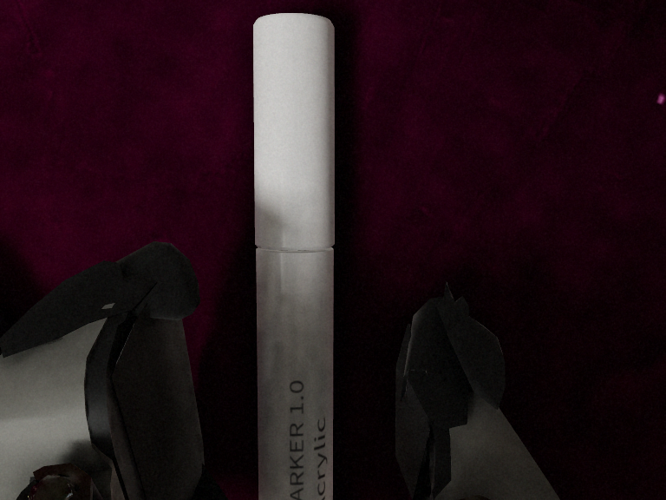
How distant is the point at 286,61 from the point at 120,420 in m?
0.07

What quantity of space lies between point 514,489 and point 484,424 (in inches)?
0.44

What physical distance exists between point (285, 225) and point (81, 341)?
4.7 cm

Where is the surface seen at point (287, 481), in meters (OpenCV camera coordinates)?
(-0.009, 0.044, 0.133)

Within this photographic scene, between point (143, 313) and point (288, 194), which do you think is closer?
point (143, 313)

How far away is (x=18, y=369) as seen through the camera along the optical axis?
0.09m

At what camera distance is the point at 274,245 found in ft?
0.42

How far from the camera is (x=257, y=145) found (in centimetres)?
13.0

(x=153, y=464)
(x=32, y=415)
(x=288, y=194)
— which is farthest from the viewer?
(x=288, y=194)

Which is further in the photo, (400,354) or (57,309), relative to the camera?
(400,354)

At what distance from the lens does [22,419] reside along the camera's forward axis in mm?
84

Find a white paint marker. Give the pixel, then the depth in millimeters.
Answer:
(308, 409), 132 millimeters

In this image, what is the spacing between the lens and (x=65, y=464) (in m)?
0.08

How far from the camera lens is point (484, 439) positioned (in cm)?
10.4

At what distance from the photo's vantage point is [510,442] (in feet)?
0.34

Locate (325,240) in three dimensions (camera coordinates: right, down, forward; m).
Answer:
(-0.001, -0.002, 0.130)

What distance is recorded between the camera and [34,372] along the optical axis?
8.7cm

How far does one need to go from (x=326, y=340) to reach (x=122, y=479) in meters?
0.05
